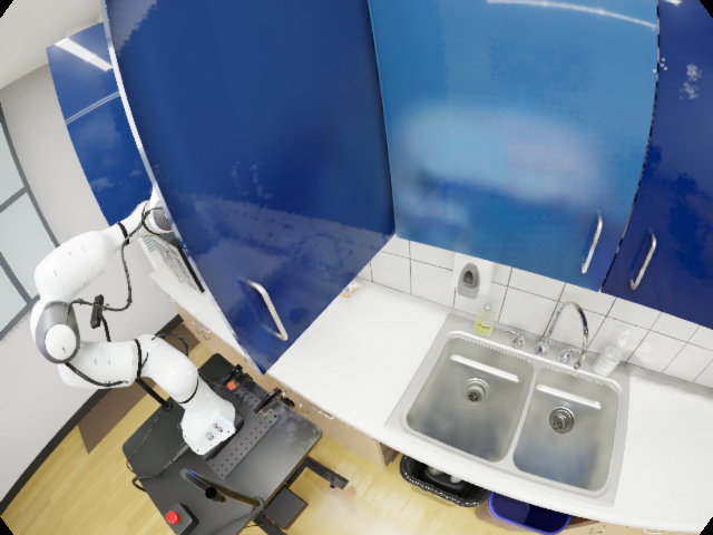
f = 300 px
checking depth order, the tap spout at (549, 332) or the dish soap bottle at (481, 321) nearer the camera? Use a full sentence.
In the comparison between the tap spout at (549, 332) and the dish soap bottle at (481, 321), the closer to the camera is the tap spout.
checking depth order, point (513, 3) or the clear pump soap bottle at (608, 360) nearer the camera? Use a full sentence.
In the comparison between point (513, 3) and the clear pump soap bottle at (608, 360), the closer to the camera is point (513, 3).
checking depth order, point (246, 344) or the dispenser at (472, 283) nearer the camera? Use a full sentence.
In the comparison between point (246, 344) and the dispenser at (472, 283), the closer to the camera is point (246, 344).
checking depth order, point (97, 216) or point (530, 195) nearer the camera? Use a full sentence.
In the comparison between point (97, 216) and point (530, 195), the closer to the camera is point (530, 195).
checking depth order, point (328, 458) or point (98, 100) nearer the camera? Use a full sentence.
In the comparison between point (328, 458) and point (98, 100), the closer to the camera is point (98, 100).
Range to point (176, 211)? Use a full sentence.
The picture puts point (176, 211) at a depth of 257 millimeters.
